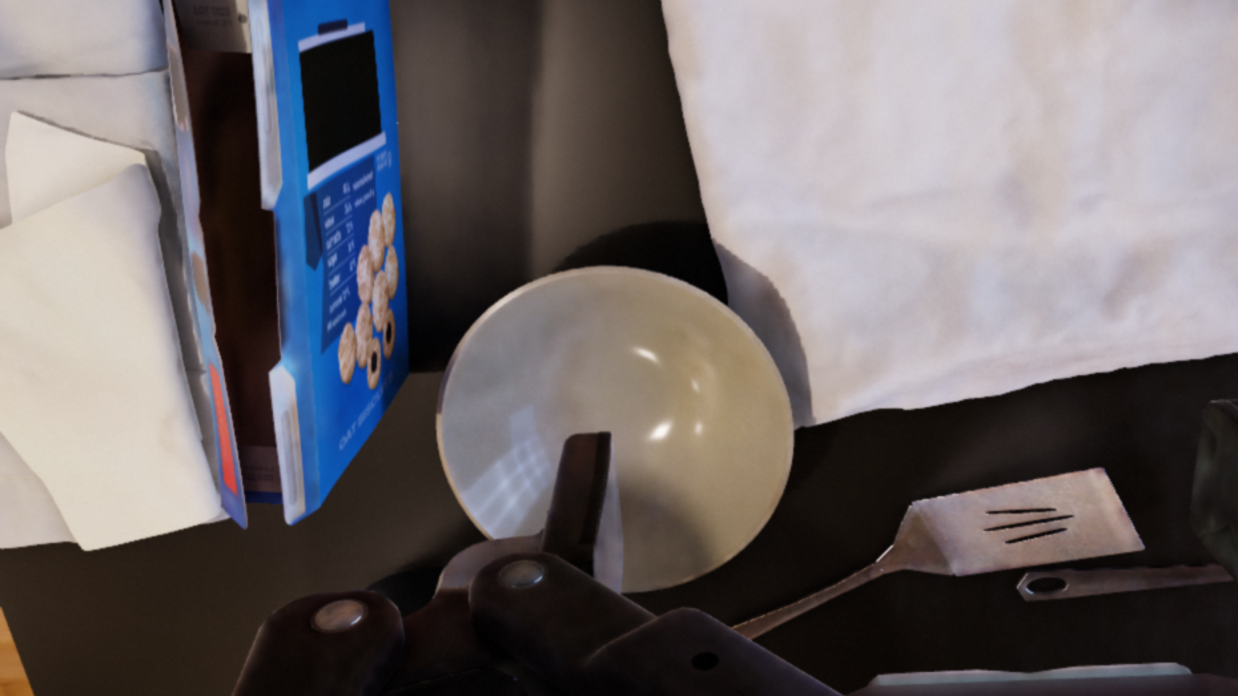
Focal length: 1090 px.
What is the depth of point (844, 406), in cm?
50.4
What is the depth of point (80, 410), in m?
0.531
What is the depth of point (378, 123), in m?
0.479
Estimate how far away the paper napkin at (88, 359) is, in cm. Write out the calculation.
Actual size ≈ 21.3 cm
Edges: (40, 121), (125, 542)
Apparent size = sqrt((125 - 40)^2 + (542 - 121)^2) = 429 px
Distance from the camera = focal length * actual size / apparent size = 1090 * 21.3 / 429 = 54.1 cm
